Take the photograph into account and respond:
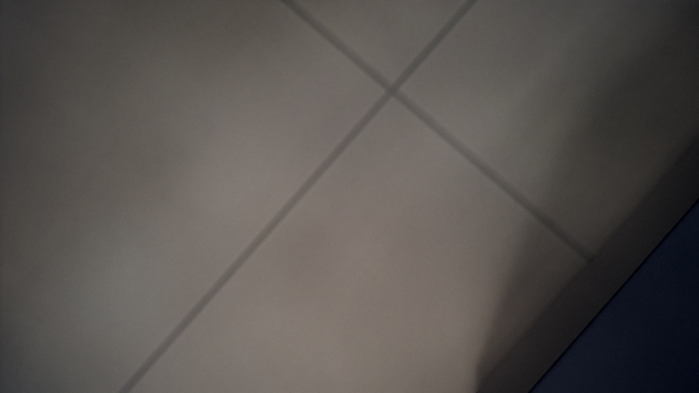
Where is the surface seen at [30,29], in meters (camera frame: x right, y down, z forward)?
(-0.395, -0.207, 1.043)

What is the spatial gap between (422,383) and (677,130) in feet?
1.399

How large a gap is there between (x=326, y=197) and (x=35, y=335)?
38.3 cm

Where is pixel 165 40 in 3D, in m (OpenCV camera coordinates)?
(-0.226, -0.192, 1.036)

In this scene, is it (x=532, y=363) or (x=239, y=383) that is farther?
(x=239, y=383)

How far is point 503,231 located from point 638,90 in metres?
0.235

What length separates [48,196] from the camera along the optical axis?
101.8 centimetres

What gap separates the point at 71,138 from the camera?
1.026m

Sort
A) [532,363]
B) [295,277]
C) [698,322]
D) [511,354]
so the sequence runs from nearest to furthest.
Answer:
[698,322]
[532,363]
[511,354]
[295,277]

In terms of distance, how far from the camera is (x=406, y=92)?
3.343 feet

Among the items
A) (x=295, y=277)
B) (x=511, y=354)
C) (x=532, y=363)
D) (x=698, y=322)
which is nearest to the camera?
(x=698, y=322)

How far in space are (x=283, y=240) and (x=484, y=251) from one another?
0.780 ft

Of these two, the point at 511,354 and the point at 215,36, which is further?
the point at 215,36

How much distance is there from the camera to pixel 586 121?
100.8cm

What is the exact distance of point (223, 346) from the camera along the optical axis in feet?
3.253

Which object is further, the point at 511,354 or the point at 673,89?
the point at 673,89

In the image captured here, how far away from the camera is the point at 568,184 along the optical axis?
3.281 ft

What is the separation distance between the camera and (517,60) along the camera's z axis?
101.9cm

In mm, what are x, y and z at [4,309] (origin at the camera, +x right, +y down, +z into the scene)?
(-412, 135, 1005)

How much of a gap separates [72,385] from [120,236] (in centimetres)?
18.4

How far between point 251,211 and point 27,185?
27.5 cm

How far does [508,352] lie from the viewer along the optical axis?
0.980m

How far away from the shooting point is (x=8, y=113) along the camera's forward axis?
1032 millimetres
